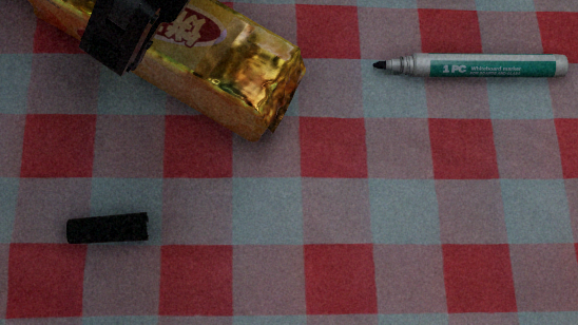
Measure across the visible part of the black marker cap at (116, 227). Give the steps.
Physical size ~ 4.3 cm
Endpoints: (66, 230), (146, 226)
Size in the image = sqrt((146 - 66)**2 + (230 - 226)**2) = 80 px
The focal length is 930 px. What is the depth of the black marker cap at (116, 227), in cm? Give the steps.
Distance from the camera = focal length * physical size / size in the image = 930 * 4.3 / 80 = 50.0 cm
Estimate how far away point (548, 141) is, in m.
0.585
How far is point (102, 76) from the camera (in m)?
0.567
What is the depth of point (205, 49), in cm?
53.3
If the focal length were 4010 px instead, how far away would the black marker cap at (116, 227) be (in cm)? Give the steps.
Distance from the camera = focal length * physical size / size in the image = 4010 * 4.3 / 80 = 215.5 cm
